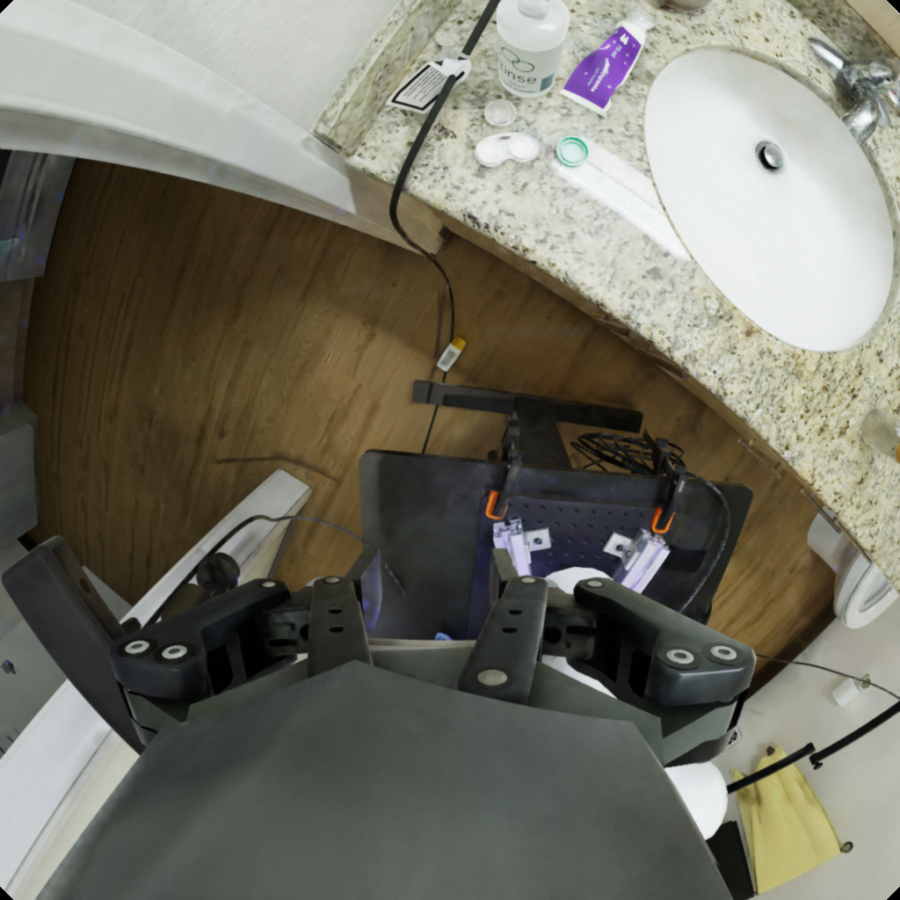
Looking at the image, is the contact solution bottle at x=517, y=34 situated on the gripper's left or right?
right

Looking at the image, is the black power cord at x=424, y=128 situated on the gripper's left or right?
left

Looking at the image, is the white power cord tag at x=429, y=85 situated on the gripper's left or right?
left

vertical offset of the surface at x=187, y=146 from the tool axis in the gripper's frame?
9.3 inches up

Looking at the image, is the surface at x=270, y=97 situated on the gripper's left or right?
left

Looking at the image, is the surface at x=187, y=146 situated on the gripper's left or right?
left

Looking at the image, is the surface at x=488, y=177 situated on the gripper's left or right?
right

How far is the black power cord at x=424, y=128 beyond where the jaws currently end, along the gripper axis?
6.8 inches

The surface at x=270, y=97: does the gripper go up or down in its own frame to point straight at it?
up

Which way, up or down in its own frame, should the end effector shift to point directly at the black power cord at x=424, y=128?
up

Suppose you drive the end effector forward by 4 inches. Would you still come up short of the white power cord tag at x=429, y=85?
yes

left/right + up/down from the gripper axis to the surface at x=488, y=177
1.7 inches right; 12.0 inches up

